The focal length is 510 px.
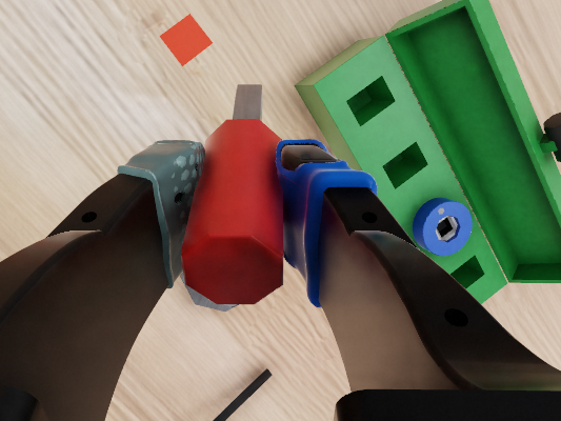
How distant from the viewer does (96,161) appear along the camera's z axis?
0.263 meters

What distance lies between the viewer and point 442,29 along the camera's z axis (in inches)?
10.29

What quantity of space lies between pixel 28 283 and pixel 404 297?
0.155 ft

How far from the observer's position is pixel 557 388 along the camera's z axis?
45 mm

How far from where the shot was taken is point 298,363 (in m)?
0.329

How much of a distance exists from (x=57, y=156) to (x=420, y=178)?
19.7cm

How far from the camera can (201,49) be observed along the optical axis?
267mm

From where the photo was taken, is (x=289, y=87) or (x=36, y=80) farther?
(x=289, y=87)

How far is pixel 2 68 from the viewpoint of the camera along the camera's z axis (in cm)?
24.0

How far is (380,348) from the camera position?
0.073 m

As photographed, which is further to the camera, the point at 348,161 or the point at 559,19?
the point at 559,19

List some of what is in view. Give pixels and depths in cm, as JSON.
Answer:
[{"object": "blue wheel", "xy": [446, 228], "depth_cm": 29.7}]

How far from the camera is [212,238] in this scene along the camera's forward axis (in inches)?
3.51

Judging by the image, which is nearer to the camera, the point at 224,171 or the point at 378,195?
the point at 224,171

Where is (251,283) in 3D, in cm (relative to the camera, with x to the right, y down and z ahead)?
(-0.6, 1.4, 9.6)

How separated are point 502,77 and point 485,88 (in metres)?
0.024

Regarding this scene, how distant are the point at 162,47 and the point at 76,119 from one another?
0.058m

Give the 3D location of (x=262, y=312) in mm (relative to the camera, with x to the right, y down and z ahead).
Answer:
(-11, 63, 313)
